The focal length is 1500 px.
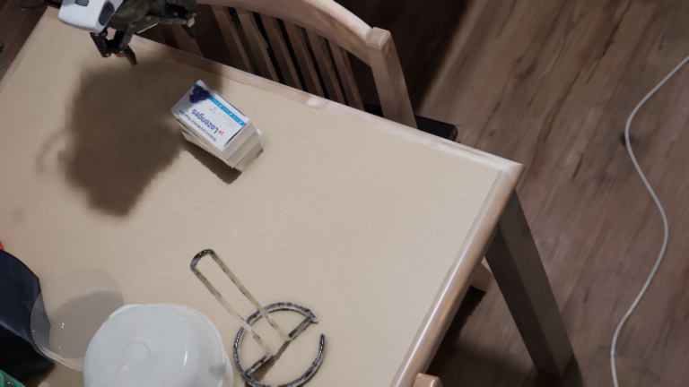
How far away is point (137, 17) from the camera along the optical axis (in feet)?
6.661

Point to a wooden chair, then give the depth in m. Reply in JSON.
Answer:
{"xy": [328, 24], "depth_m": 2.298}

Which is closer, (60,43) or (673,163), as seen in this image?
(60,43)

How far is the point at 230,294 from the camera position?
2215 mm

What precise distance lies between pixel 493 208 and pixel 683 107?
999 mm

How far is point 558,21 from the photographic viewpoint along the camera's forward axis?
125.84 inches

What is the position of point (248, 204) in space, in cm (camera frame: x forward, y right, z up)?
(227.6, -14.6, -1.7)

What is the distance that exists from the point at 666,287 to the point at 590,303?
0.145 metres

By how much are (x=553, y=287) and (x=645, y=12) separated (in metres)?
0.642

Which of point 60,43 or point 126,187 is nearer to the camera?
point 126,187

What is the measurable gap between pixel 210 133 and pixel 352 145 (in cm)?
21.4

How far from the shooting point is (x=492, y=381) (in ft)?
9.425

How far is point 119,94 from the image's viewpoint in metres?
2.440

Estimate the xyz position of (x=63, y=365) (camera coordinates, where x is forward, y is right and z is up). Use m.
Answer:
(2.238, -0.418, -0.257)

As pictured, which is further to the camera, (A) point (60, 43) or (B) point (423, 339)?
(A) point (60, 43)

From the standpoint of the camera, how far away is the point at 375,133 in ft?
7.451

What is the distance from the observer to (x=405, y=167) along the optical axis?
87.77 inches

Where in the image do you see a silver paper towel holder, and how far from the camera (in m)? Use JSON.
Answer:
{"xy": [286, 305], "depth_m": 2.169}

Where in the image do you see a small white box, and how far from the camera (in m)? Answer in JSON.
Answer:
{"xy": [216, 112], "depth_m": 2.255}

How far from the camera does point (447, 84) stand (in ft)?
10.508
